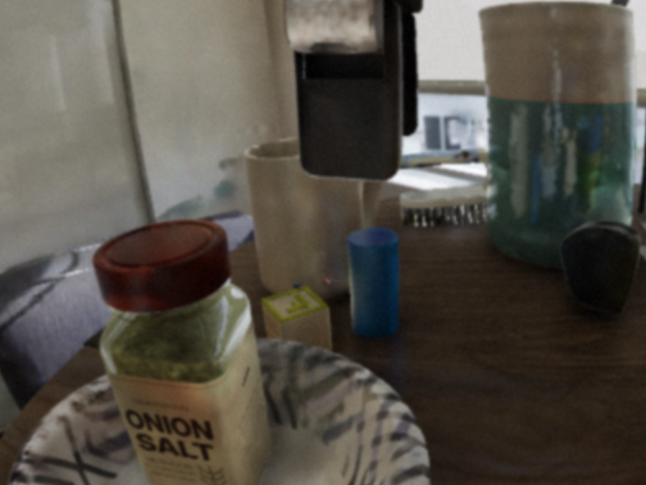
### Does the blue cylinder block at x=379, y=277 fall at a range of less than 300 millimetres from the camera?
yes

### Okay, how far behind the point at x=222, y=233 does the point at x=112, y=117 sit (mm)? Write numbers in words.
one thousand two hundred fifty-seven millimetres

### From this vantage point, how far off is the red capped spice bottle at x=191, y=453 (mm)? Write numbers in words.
one hundred thirty-eight millimetres

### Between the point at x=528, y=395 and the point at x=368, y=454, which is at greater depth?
the point at x=528, y=395

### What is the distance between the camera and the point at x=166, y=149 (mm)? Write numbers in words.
one thousand five hundred thirty-nine millimetres

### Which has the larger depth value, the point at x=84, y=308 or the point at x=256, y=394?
the point at x=84, y=308

